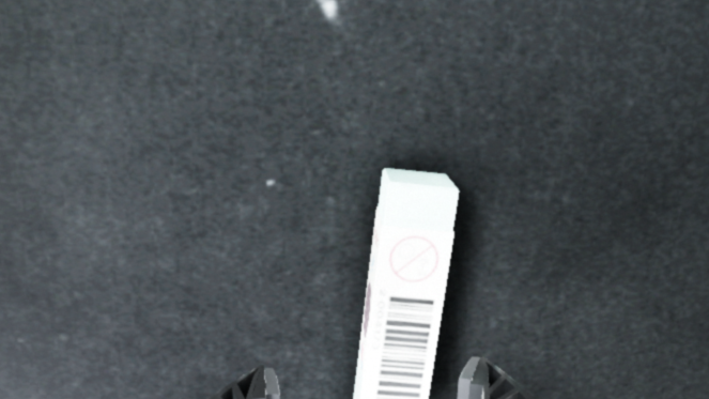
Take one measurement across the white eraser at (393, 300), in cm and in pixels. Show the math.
True span ≈ 1.8 cm
Edges: (365, 297), (442, 306)
Span in pixels = √((442 − 365)² + (306 − 297)²) = 78 px
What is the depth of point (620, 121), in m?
0.14
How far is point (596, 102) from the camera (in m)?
0.14
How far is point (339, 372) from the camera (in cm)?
15.1
